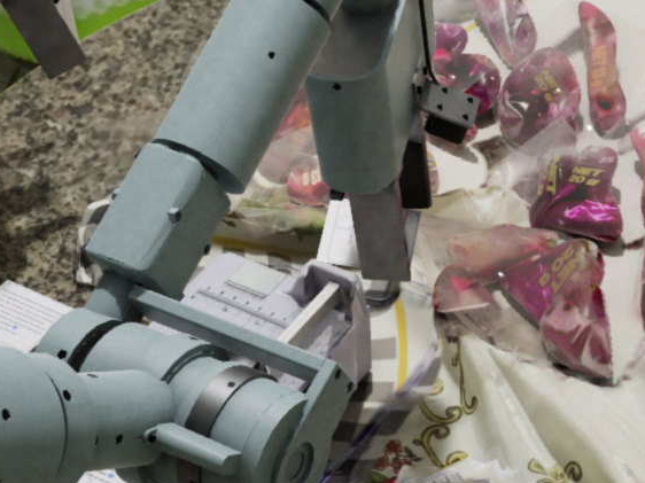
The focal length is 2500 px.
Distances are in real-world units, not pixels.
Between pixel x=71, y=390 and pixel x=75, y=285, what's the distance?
0.66 metres
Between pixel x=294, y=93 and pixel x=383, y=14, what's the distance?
0.16 metres
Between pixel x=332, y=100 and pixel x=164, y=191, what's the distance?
0.17 metres
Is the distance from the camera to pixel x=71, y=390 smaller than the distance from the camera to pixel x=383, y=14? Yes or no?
yes
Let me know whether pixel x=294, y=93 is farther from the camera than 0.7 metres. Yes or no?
yes
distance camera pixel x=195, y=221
1.24 metres
